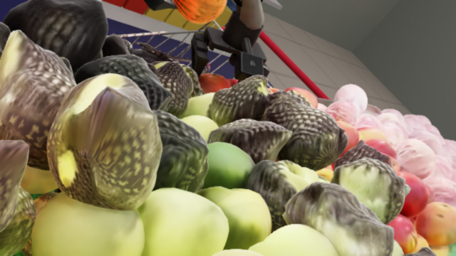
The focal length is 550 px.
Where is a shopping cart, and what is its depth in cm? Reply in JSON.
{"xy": [302, 75], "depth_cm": 193.5}
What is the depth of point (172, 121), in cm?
50.4
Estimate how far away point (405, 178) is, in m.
0.918
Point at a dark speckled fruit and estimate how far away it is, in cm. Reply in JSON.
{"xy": [318, 210], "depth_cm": 48.3}
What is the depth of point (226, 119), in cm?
75.0
